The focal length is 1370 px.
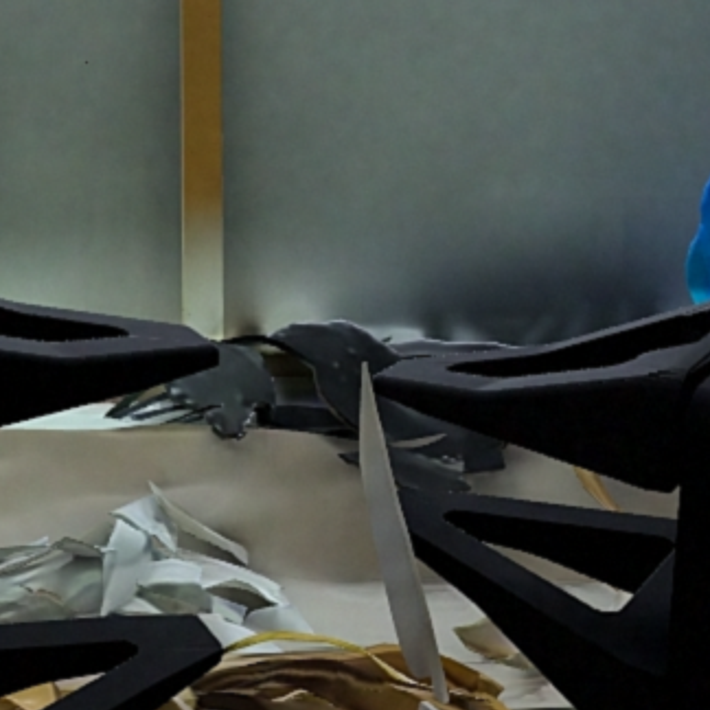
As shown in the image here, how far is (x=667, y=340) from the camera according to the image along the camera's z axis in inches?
11.07

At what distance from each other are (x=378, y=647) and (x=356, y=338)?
36.1cm

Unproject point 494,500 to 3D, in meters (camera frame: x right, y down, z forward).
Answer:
(0.030, 0.032, 0.306)

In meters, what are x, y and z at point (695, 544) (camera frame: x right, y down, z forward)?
(0.056, 0.031, 0.234)

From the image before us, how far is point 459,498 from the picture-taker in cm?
30.6

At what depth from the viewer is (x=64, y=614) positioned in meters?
0.702

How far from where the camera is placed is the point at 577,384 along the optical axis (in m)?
0.244

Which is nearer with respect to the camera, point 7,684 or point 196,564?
point 7,684

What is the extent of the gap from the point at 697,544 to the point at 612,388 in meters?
0.029

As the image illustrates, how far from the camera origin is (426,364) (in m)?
0.293

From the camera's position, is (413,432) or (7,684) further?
(413,432)

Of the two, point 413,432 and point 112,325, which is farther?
point 413,432

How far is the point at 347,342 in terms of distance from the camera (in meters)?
0.893

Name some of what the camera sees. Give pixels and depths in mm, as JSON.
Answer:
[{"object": "pale grey strip", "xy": [375, 478], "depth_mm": 278}]

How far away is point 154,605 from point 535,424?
0.503 metres

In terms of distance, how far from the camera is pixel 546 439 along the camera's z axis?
25.2 cm

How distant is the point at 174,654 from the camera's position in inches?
9.83
